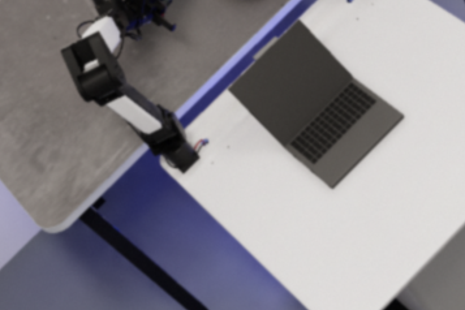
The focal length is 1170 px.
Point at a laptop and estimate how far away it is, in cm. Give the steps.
Pixel: (297, 100)
Endpoints: (263, 53), (368, 154)
Size in the image = √((368 − 263)² + (154 − 53)²) = 146 px
Real size ≈ 32.2 cm
Depth = focal length × real size ÷ size in the image = 1170 × 32.2 ÷ 146 = 258.0 cm
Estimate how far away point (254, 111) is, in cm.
253.3
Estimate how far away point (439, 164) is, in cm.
239.2
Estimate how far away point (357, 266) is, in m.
2.340
